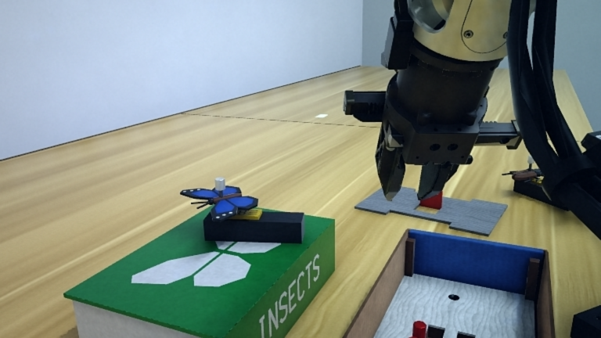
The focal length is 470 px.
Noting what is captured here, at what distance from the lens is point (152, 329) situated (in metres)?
0.35

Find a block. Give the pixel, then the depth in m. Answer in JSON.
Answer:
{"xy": [264, 229], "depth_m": 0.452}

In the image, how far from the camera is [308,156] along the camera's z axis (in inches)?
39.05

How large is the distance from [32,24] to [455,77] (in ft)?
3.57

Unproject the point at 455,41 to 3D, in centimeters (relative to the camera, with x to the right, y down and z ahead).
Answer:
(7.0, -5.8, 21.3)

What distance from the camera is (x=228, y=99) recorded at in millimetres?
1773

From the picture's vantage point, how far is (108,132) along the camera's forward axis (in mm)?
1263

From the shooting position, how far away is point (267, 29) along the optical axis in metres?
1.98

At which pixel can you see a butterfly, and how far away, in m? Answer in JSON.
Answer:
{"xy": [235, 199], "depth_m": 0.458}

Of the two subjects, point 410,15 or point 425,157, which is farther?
point 425,157

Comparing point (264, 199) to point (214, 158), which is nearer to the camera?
point (264, 199)

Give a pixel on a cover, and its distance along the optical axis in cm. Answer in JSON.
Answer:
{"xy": [457, 215], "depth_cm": 65.8}

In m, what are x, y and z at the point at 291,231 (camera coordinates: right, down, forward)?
(-0.009, 0.059, 0.449)

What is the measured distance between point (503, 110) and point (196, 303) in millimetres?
1325

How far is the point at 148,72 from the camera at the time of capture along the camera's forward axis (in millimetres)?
1381

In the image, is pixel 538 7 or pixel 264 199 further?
pixel 264 199

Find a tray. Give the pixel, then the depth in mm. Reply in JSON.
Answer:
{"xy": [432, 253], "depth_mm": 474}

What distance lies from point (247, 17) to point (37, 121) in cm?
97.5

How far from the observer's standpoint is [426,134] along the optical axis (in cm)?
25.5

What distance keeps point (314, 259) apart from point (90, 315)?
0.664ft

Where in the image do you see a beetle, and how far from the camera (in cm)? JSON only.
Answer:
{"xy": [537, 173], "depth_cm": 73.5}

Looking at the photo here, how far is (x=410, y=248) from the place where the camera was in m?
0.47
